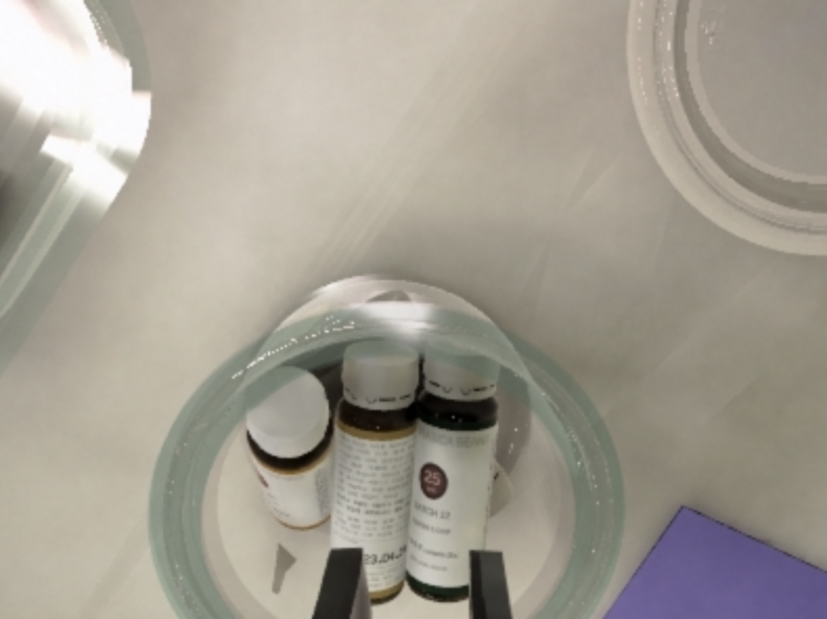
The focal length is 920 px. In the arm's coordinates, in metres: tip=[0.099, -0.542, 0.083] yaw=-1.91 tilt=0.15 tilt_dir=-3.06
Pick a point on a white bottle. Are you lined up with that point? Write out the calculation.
White bottle: pixel (382, 442)
Where the gripper would land: (406, 434)
Offset right in the image ~ -0.007 m
Offset up in the image ~ 0.000 m
Image right, in the arm's axes = (cos(yaw), sin(yaw)) = (cos(-1.91), sin(-1.91)) = (-0.333, -0.943)
Image up, in the arm's axes = (-sin(yaw), cos(yaw)) = (0.943, -0.333)
Move = offset right * image right + offset up * image up = -0.007 * (-0.333, -0.943) + 0.000 * (0.943, -0.333) = (0.002, 0.007) m
New position = tip + move = (0.099, -0.542) + (0.002, 0.007) = (0.101, -0.535) m
Length of the move = sqrt(0.002**2 + 0.007**2) = 0.007 m
Lined up (within 0.02 m)? 0.007 < 0.02, so yes
